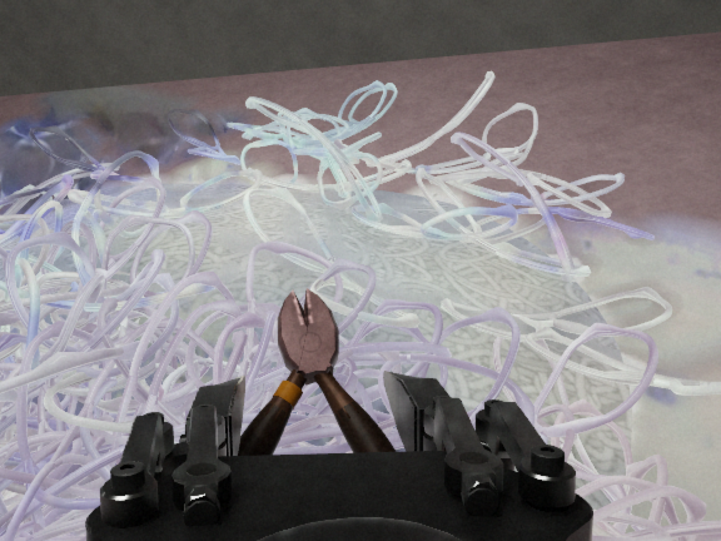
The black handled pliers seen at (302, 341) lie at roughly 23.9 centimeters from the camera.
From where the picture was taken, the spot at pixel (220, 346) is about 27.5 centimeters away.
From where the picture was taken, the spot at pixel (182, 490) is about 11.3 centimeters away.
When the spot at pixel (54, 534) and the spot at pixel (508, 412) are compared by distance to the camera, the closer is the spot at pixel (508, 412).
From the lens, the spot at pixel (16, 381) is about 22.2 centimeters away.
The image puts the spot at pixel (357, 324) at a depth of 36.5 centimeters.
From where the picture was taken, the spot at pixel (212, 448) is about 12.8 centimeters away.
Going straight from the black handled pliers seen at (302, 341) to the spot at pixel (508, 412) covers 10.7 centimeters.
